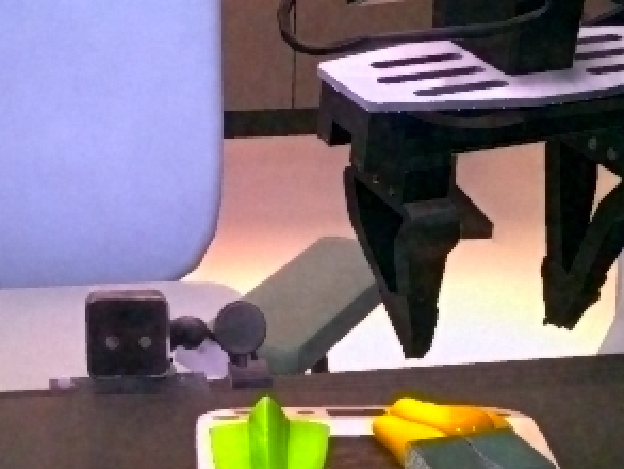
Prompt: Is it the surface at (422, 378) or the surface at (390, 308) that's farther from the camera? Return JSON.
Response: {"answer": "surface at (422, 378)"}

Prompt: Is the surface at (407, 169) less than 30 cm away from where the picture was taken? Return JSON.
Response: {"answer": false}

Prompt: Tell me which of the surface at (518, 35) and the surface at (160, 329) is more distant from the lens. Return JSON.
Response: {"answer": "surface at (160, 329)"}

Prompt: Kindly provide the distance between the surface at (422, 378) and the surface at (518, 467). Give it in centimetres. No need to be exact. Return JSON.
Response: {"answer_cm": 24}

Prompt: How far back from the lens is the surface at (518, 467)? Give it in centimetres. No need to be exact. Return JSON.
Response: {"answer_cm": 55}

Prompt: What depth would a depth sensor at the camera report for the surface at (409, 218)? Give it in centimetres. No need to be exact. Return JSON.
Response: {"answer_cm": 52}

